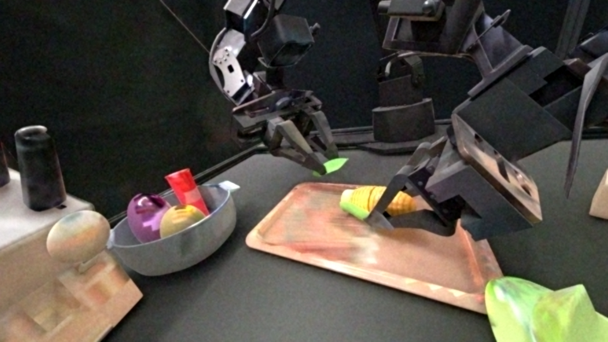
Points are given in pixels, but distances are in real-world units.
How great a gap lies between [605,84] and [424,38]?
83 mm

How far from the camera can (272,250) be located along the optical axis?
0.613ft

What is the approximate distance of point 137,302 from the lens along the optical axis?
6.70 inches

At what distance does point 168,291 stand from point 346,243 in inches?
6.95

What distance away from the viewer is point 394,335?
11.8 cm

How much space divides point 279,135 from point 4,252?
0.672 feet

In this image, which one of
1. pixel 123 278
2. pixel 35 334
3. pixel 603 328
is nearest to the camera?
pixel 603 328

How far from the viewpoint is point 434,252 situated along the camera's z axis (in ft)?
0.542

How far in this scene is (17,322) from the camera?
0.105 meters

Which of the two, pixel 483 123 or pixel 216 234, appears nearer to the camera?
pixel 483 123

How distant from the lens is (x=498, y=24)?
10.0cm

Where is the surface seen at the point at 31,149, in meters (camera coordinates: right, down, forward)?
(-0.139, -0.011, 0.095)

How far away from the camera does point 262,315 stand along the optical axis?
142 millimetres

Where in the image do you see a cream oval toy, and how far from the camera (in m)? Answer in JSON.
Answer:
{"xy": [72, 242], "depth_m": 0.109}

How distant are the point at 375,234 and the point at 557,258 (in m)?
0.132

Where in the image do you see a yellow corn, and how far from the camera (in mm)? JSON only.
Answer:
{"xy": [359, 200], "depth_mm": 201}

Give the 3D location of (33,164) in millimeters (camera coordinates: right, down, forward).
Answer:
(-142, -4, 98)

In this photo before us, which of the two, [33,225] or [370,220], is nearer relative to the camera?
[33,225]

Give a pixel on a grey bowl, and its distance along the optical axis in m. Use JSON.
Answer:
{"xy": [147, 257], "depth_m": 0.165}

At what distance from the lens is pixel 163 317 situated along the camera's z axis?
153 mm
